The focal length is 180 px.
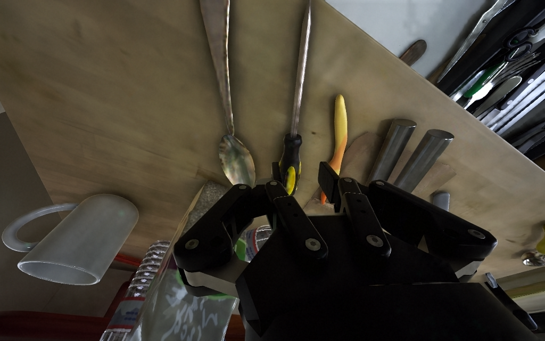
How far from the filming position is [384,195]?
4.36 inches

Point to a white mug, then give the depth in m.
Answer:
(107, 217), 0.241 m

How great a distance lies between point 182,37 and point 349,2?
277 millimetres

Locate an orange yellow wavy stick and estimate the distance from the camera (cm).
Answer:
(340, 147), 20.6 cm

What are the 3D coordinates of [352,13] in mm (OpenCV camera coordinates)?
(127, -250, 283)

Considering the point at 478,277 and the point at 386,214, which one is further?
the point at 478,277

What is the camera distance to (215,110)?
187 mm

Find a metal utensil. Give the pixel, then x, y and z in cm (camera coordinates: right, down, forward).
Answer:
(503, 88), at (42.8, -15.1, 33.0)

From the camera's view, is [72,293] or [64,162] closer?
[64,162]

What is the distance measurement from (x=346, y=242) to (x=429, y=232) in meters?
0.043

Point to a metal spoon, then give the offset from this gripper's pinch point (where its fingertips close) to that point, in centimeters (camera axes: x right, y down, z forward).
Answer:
(214, 13), offset (-6.7, -11.6, -3.7)

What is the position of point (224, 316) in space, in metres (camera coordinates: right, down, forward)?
(-0.043, 0.130, 0.159)

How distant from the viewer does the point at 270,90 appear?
17.3 centimetres

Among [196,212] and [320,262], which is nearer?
[320,262]

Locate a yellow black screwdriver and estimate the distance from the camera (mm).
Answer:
(291, 173), 208 mm

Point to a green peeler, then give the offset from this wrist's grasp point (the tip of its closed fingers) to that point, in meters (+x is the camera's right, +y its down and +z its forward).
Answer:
[479,86], offset (0.339, -0.148, 0.143)

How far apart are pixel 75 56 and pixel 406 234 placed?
28.9cm

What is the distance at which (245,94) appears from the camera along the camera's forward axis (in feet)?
0.577

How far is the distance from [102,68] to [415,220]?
0.899 ft

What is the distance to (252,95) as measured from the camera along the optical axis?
0.579 ft

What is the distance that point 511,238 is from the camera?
1.192 ft

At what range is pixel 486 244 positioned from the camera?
0.073 metres

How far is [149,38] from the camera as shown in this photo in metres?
0.147
